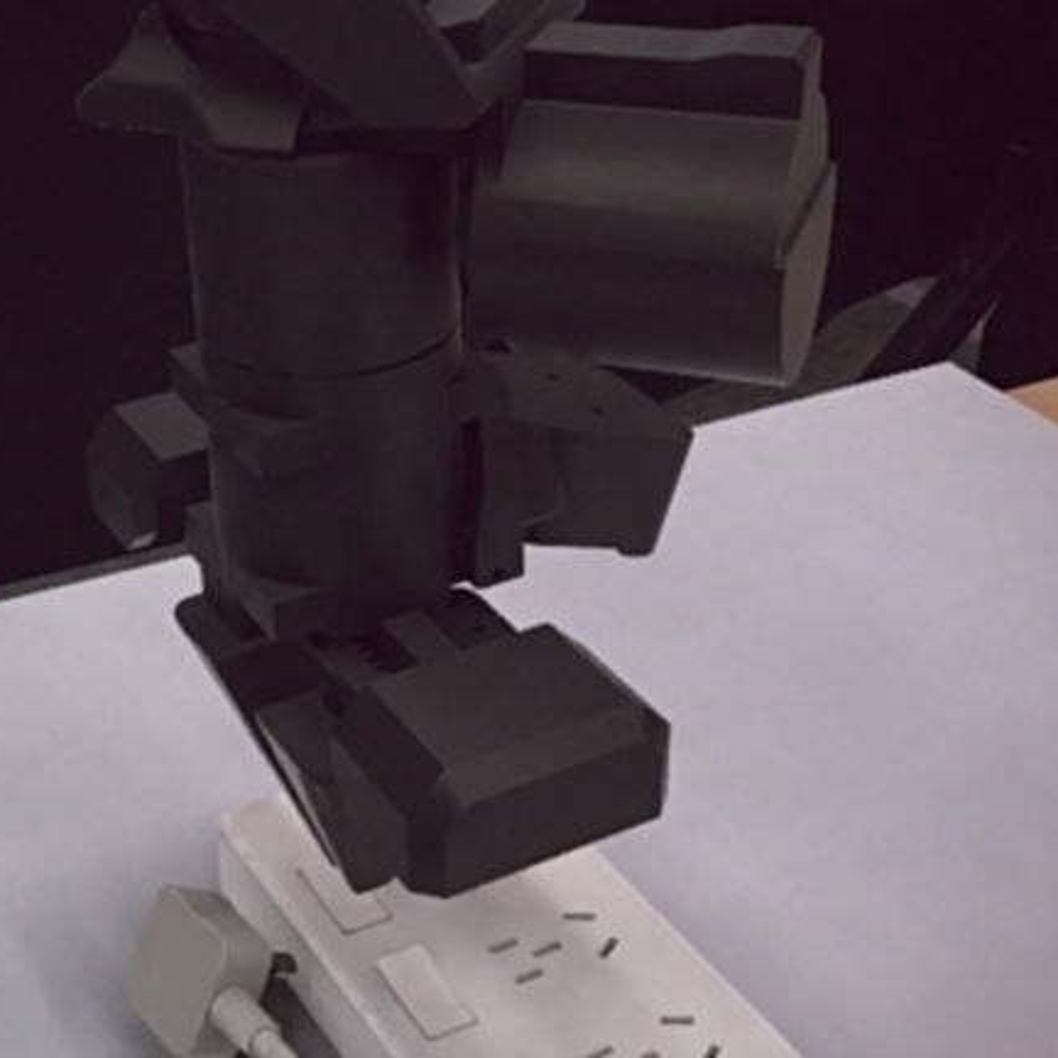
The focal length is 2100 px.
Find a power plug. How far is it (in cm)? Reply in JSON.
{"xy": [206, 995], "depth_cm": 51.8}
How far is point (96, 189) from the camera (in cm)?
178.8
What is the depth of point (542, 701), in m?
0.425
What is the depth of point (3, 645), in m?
0.708
